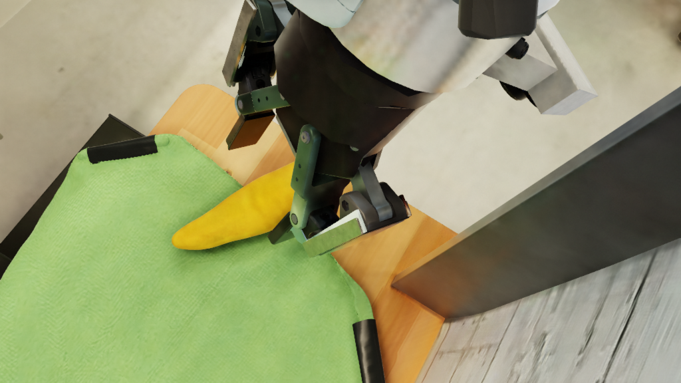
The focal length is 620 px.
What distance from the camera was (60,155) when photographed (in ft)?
3.339

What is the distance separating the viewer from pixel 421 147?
3.600ft

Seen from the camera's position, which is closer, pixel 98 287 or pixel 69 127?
pixel 98 287

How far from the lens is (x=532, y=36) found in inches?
11.18

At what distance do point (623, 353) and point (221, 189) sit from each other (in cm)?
30.0

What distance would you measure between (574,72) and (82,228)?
0.314 metres

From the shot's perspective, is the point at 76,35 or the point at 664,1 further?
the point at 664,1

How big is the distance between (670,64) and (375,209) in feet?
3.739

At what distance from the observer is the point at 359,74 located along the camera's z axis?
24.5 cm

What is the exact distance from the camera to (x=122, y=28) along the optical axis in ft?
3.626

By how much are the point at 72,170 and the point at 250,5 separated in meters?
0.196

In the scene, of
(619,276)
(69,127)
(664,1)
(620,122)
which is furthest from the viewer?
(664,1)

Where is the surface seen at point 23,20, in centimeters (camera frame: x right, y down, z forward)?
(-55.3, -29.9, 108.8)

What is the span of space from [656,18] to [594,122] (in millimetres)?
287

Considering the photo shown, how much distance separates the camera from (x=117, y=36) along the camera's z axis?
43.25 inches

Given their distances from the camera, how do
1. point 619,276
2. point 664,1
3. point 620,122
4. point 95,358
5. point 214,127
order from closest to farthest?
point 619,276
point 95,358
point 214,127
point 620,122
point 664,1

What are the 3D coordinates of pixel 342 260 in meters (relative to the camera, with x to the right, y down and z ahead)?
(0.002, 0.048, 0.426)

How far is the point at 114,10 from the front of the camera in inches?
43.87

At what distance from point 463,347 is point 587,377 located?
16.2cm

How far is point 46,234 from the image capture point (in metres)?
0.412

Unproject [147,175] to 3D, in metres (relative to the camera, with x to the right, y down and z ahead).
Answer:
(-0.132, -0.011, 0.426)

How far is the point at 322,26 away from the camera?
9.68 inches
